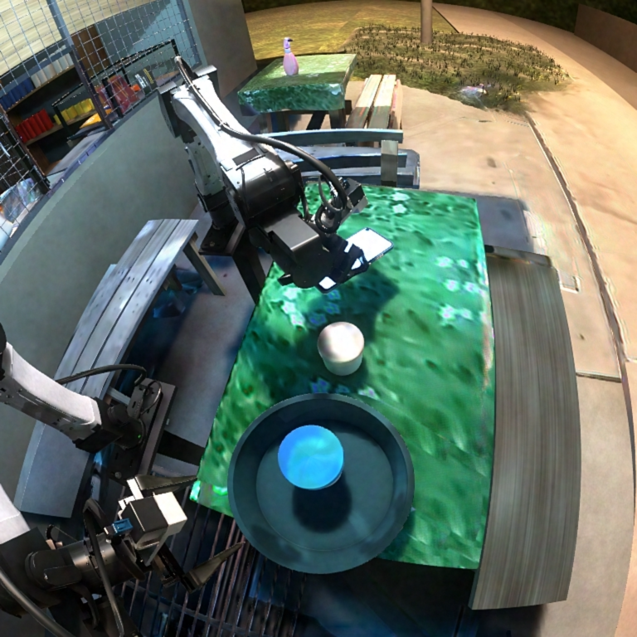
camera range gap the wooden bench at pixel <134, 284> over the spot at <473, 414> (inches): 21
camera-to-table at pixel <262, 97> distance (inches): 53
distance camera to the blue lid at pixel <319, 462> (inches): 15
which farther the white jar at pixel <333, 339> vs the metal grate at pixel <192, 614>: metal grate
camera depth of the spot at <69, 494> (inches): 38
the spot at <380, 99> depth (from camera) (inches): 60
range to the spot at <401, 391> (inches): 21
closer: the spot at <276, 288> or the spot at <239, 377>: spot at <239, 377>
